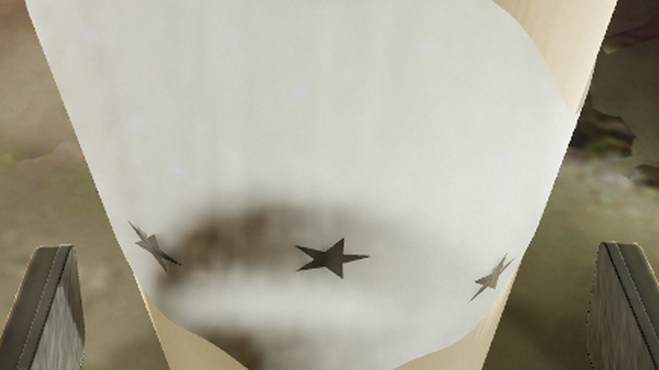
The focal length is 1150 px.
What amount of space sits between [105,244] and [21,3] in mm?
95

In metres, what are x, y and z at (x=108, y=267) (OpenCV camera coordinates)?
(-0.053, 0.020, 0.276)

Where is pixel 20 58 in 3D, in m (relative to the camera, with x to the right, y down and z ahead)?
(-0.086, -0.035, 0.322)

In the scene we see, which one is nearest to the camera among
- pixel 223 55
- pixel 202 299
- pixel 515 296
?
pixel 223 55

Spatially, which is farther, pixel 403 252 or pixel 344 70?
pixel 403 252

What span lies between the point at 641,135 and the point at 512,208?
0.15m

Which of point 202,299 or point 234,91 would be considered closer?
point 234,91

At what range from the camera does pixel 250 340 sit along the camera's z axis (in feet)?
0.57

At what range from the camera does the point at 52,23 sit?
5.35 inches

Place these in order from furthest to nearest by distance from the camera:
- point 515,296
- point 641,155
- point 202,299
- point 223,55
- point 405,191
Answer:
point 641,155
point 515,296
point 202,299
point 405,191
point 223,55

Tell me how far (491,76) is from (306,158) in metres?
0.02

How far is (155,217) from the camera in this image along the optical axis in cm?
15.7

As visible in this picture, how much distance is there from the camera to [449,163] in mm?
139

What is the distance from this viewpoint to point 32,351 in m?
0.16

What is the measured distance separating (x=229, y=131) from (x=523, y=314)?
0.15 metres

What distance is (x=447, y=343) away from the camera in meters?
0.18

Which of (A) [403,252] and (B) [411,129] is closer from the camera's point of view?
(B) [411,129]

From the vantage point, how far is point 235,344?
177 mm

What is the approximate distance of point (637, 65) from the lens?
1.049 ft

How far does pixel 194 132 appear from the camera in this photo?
0.13 metres

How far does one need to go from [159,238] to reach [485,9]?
0.06 m

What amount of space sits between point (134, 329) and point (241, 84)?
0.15 m

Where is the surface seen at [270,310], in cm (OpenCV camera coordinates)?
(-0.8, 1.8, 16.5)
